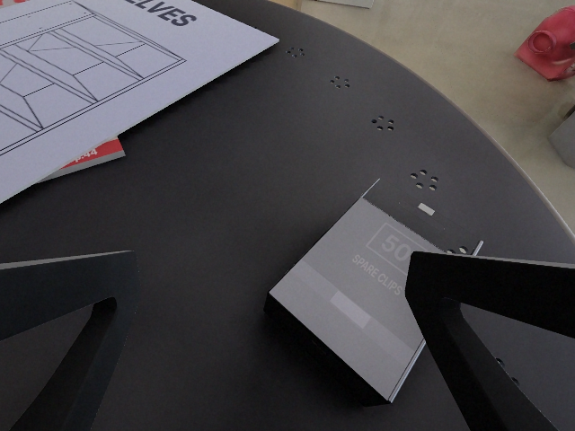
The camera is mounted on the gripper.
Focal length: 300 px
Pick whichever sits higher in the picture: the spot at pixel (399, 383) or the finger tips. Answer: the finger tips
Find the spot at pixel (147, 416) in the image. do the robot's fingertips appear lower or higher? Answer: higher
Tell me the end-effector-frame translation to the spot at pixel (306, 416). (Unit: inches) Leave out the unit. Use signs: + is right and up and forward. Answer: (+0.6, -2.5, +0.3)
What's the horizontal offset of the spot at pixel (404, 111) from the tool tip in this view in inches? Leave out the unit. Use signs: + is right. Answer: +4.2
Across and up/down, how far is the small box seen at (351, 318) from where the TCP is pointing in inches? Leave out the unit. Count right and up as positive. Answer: (+1.2, -1.1)
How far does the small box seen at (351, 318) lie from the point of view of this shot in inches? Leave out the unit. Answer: 4.4
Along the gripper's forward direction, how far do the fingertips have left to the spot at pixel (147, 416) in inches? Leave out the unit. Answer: 0.2
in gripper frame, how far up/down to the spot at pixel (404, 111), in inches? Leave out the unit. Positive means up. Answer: +1.8
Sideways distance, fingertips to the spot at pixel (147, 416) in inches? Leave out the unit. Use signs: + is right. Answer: -1.7
